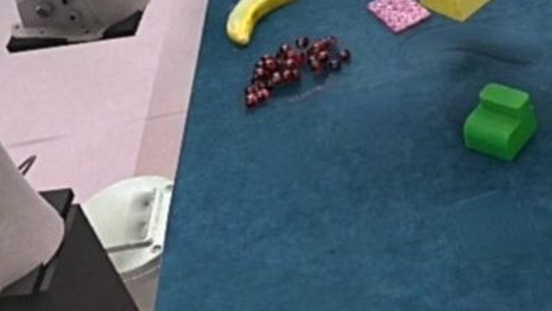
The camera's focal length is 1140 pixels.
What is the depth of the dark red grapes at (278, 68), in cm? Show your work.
Physical span ≈ 10.0 cm
Edges: (244, 90), (305, 53)
Span in the image = sqrt((305 - 244)^2 + (90 - 53)^2) = 71 px
Distance from the camera = focal length * physical span / span in the image = 1140 * 10.0 / 71 = 160.6 cm
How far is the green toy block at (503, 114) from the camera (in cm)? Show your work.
Physical span ≈ 8.2 cm
Edges: (491, 154), (512, 89)
Span in the image = sqrt((512 - 491)^2 + (154 - 89)^2) = 68 px
Distance from the camera = focal length * physical span / span in the image = 1140 * 8.2 / 68 = 137.5 cm
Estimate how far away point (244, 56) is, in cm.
160.7
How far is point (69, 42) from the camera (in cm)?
171.6
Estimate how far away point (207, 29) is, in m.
1.68
